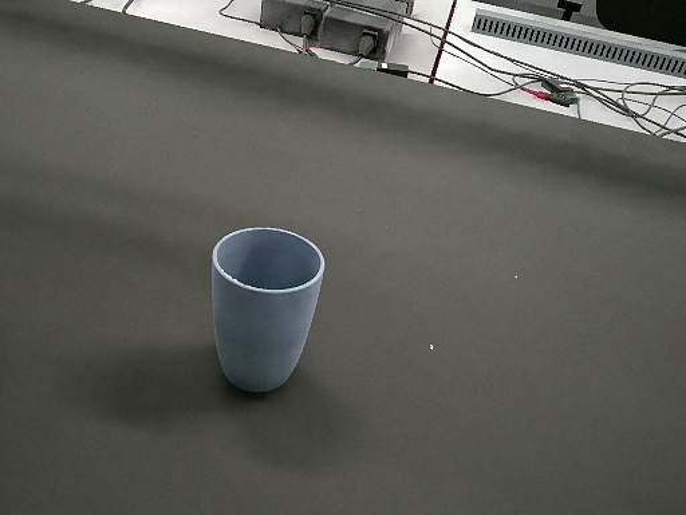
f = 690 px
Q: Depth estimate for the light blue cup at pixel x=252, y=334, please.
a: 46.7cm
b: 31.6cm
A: a
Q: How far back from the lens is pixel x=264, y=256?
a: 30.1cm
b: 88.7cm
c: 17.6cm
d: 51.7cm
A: d
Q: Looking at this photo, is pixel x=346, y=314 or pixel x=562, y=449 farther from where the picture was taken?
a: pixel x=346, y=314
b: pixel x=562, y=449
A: a
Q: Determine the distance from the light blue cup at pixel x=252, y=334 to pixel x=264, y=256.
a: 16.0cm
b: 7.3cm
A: b
